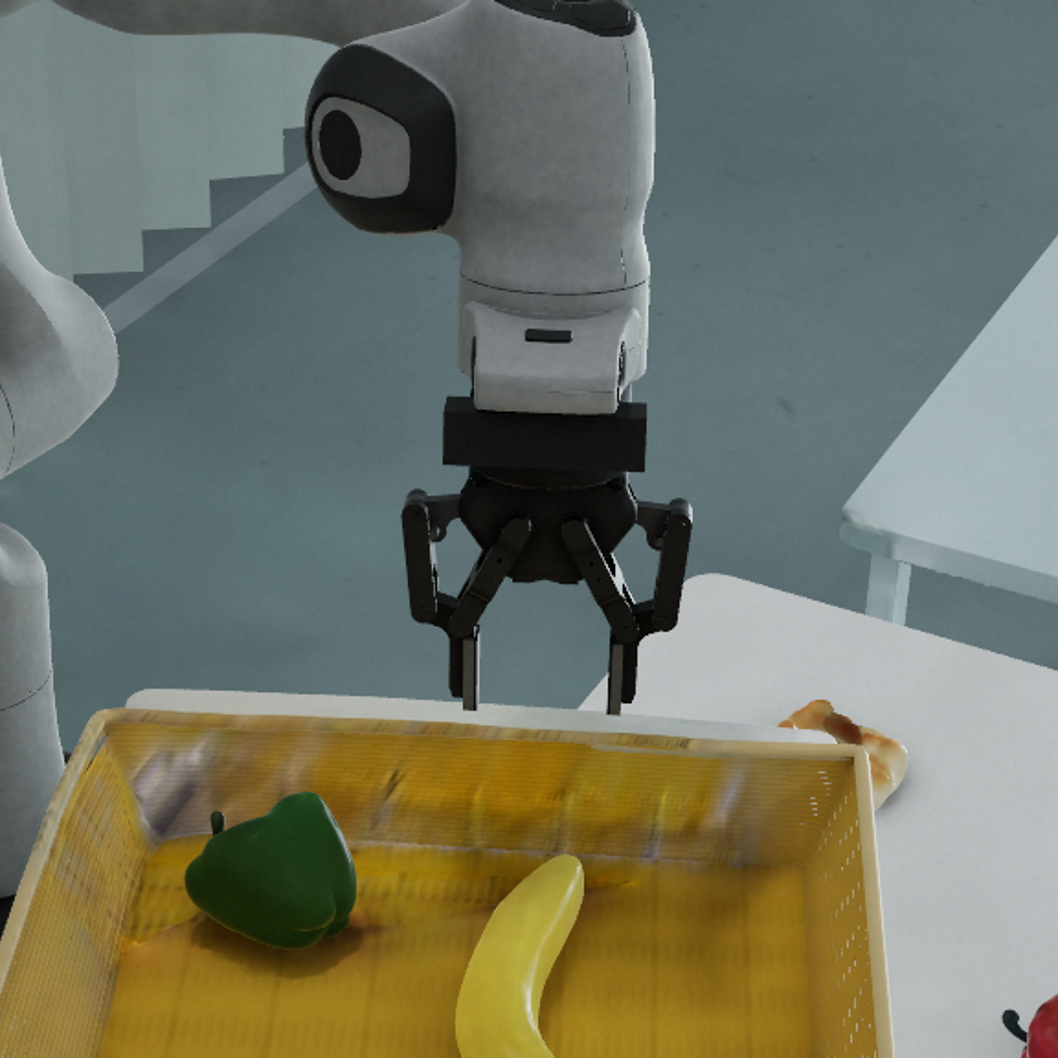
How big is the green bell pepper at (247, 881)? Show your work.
Physical size ≈ 8.0 cm
Edges: (187, 895), (352, 858)
Apparent size = sqrt((352 - 187)^2 + (895 - 858)^2) = 169 px
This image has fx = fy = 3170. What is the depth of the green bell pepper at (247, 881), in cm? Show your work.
Distance from the camera = focal length * physical size / apparent size = 3170 * 8.0 / 169 = 150.1 cm
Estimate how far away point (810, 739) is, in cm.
176.1
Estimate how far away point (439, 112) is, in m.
1.425
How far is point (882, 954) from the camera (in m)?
1.450
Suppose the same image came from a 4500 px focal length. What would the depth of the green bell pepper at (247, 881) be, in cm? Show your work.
Distance from the camera = focal length * physical size / apparent size = 4500 * 8.0 / 169 = 213.0 cm
